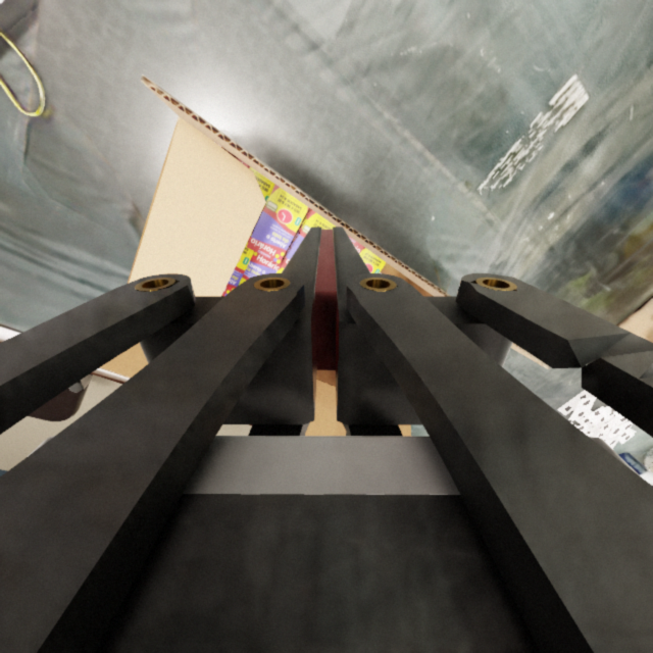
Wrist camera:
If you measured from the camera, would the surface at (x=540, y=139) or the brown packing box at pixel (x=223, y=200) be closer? That would be the brown packing box at pixel (x=223, y=200).
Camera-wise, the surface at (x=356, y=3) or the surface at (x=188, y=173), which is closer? Pretty sure it's the surface at (x=188, y=173).
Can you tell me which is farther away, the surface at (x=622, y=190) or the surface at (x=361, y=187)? The surface at (x=622, y=190) is further away.
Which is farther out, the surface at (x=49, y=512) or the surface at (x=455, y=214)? The surface at (x=455, y=214), it's more distant.
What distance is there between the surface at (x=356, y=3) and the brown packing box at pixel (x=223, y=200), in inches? About 10.9 inches apart.
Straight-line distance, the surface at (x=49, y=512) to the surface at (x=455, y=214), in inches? Roughly 20.2 inches.
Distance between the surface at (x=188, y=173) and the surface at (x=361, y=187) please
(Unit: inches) approx 9.5 inches
